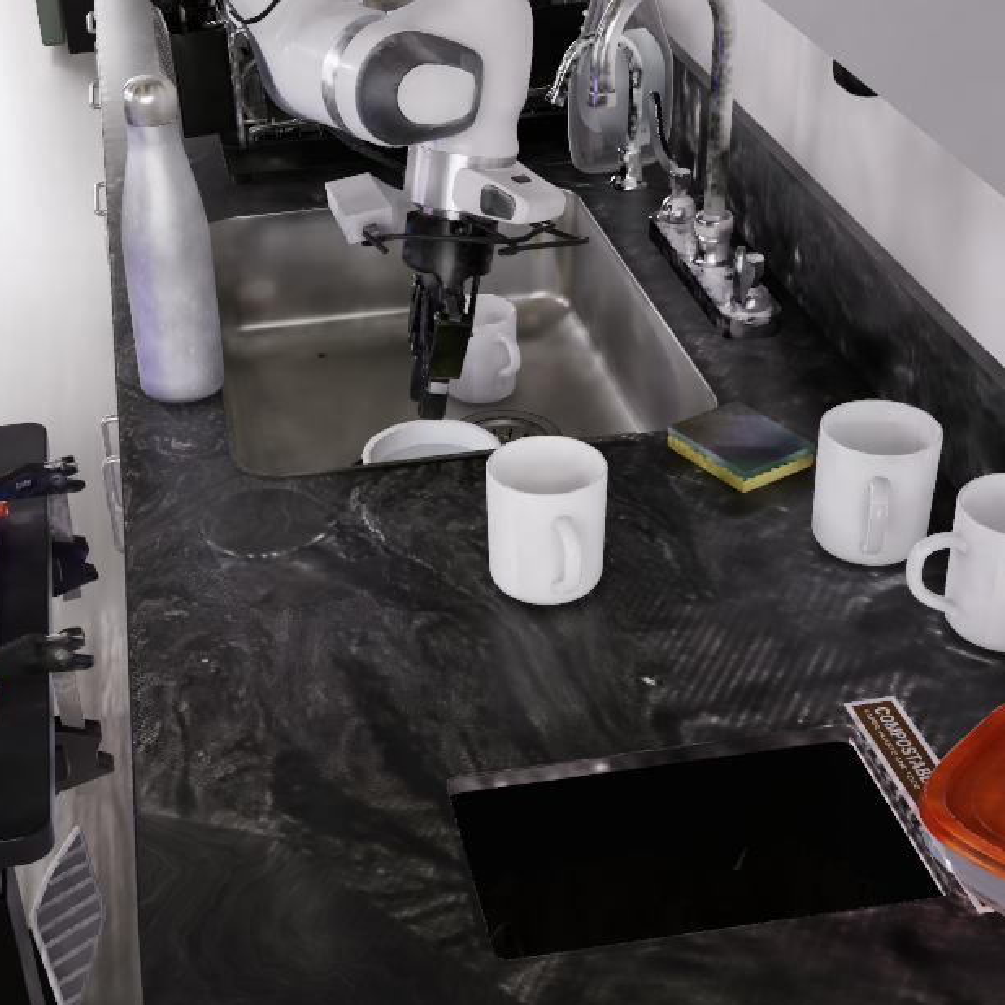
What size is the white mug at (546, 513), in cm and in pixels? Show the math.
True size: about 11.4 cm
Edge pixels: (546, 436), (546, 604)
Size in pixels = 604 - 436 = 168 px
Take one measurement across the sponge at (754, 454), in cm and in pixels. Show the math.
True size: about 8.9 cm
Edge pixels: (690, 418), (790, 474)
Size in pixels = sqrt((790 - 690)^2 + (474 - 418)^2) = 115 px
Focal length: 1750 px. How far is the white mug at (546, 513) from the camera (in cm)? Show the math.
Distance = focal length * true size / size in pixels = 1750 * 11.4 / 168 = 118.8 cm
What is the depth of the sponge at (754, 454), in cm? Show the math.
Distance = focal length * true size / size in pixels = 1750 * 8.9 / 115 = 135.4 cm
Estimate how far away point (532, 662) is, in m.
1.109
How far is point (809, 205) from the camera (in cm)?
147.0
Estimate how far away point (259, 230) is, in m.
1.770
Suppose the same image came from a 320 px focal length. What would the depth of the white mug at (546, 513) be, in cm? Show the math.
Distance = focal length * true size / size in pixels = 320 * 11.4 / 168 = 21.7 cm
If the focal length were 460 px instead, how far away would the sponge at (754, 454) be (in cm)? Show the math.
Distance = focal length * true size / size in pixels = 460 * 8.9 / 115 = 35.6 cm
